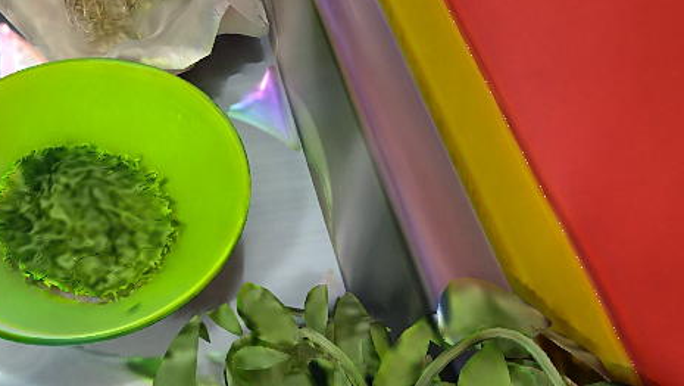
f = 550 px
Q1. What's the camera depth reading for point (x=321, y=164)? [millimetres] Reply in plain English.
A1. It's 346 millimetres away.

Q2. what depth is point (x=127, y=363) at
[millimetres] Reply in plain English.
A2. It's 267 millimetres away.

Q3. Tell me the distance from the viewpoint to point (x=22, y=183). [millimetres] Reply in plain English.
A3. It's 294 millimetres away.

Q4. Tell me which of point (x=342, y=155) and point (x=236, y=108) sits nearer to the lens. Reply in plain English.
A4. Closer: point (x=342, y=155)

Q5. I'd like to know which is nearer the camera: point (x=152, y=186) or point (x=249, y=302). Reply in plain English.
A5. Pretty sure it's point (x=249, y=302).

